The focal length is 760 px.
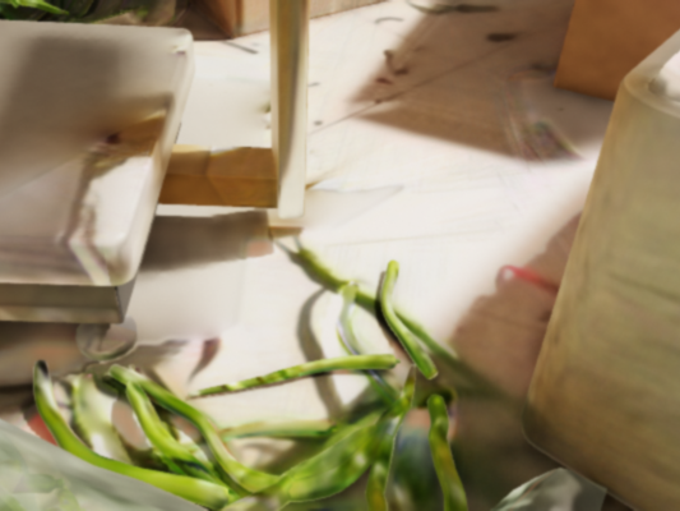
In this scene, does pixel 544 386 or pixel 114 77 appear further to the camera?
pixel 114 77

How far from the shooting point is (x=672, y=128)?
30.5 cm

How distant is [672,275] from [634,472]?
0.14 meters

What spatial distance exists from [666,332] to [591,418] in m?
0.08

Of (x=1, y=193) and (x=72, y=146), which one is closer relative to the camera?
(x=1, y=193)

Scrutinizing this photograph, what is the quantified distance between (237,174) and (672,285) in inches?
12.69

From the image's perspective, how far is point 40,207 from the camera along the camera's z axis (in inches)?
17.22

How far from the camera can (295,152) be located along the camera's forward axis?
1.759 feet

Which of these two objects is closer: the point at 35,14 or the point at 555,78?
the point at 555,78

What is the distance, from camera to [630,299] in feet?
1.19

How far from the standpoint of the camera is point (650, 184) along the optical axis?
32.4 centimetres

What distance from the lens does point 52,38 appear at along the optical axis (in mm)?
592

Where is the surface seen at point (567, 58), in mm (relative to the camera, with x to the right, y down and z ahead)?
(238, -206, 790)

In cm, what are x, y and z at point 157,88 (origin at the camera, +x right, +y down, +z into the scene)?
(-13.0, -11.9, 54.3)

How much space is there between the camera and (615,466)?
0.43 m

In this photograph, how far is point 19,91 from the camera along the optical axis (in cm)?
53.1

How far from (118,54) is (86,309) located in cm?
21.4
